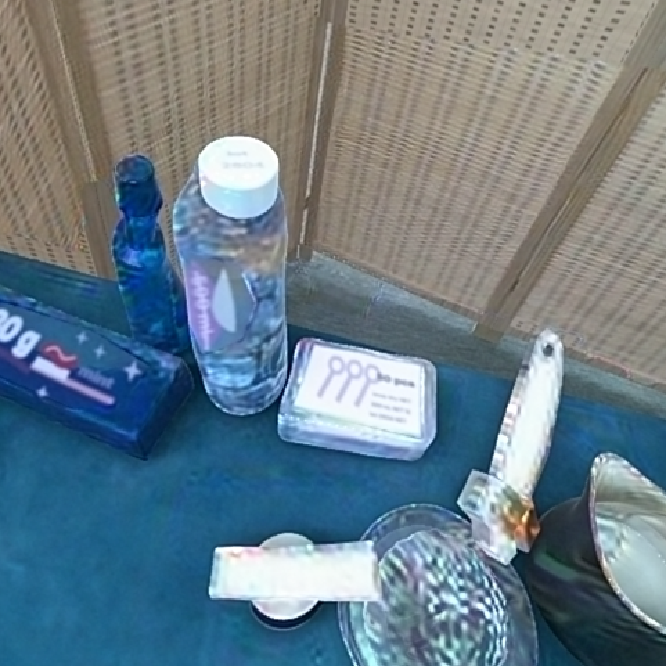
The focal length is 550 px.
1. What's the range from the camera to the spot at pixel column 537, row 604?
30.4cm or so.
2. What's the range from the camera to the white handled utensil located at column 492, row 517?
30.3cm or so.
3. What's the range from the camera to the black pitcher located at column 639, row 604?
31.2cm or so.
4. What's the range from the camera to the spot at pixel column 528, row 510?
32.1cm or so.
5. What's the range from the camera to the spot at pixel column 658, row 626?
25.3cm or so.
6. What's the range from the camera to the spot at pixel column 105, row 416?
29.9cm or so.
